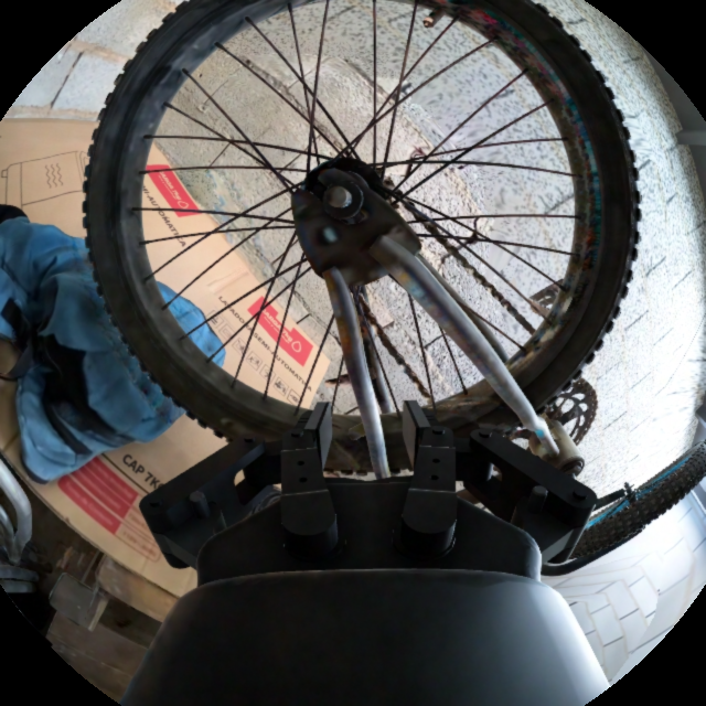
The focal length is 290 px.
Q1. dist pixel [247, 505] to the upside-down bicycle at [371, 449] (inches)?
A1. 6 inches.

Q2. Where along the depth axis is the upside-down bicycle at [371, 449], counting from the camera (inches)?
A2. 9 inches.

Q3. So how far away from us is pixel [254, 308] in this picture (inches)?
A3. 32 inches.

